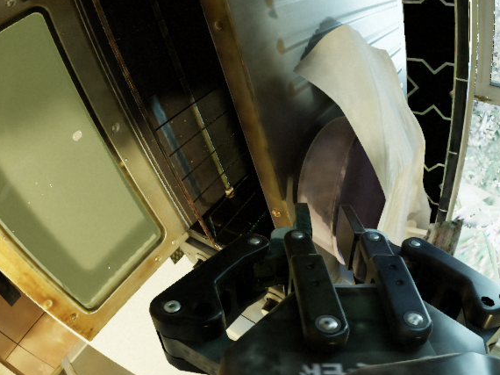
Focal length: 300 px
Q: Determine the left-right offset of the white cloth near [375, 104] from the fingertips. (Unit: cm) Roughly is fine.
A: Right 3 centimetres
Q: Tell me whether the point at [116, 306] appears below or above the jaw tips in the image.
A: Below
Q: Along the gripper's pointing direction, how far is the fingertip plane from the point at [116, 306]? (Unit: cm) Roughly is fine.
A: 8 centimetres
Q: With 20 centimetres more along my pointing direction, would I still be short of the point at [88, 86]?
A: No
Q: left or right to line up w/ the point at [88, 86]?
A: Left
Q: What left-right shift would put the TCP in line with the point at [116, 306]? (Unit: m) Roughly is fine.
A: Left 0.22 metres
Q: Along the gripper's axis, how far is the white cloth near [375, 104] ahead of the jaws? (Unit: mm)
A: 8 millimetres
